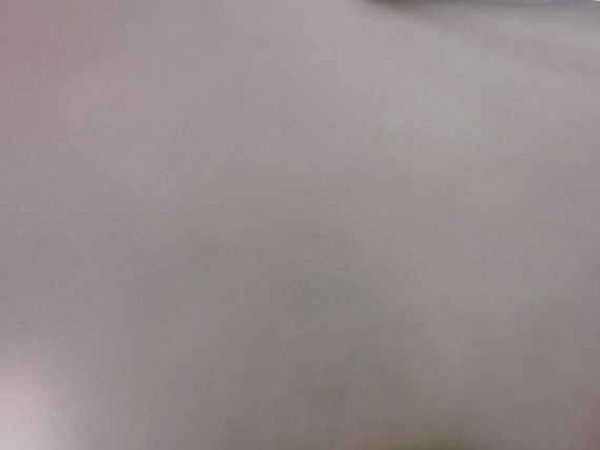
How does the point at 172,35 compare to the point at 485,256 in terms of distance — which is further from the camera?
the point at 172,35

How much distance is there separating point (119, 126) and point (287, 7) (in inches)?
2.70

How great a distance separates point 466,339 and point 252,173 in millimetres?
86

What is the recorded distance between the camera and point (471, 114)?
30.5cm

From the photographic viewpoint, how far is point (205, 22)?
1.040 feet

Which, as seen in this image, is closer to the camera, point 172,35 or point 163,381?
point 163,381

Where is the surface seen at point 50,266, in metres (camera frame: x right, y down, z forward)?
(-0.079, 0.013, 0.301)

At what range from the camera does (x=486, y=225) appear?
29.7 cm

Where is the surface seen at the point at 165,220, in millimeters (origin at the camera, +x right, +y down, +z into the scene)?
(-43, -2, 302)

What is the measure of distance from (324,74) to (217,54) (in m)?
0.037

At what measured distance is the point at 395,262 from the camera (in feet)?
0.970

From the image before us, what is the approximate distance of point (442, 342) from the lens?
0.289 meters

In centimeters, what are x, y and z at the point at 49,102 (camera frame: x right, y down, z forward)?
(-8.3, -4.0, 31.3)

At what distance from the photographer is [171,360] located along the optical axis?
0.958 ft

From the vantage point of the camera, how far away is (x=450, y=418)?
0.284 metres

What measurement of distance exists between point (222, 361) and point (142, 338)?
0.086ft

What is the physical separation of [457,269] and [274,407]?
0.071 meters

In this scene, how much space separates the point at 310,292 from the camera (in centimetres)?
29.5

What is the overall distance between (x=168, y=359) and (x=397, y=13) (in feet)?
0.447

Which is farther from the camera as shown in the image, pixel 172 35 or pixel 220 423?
pixel 172 35

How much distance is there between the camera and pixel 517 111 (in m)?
0.305
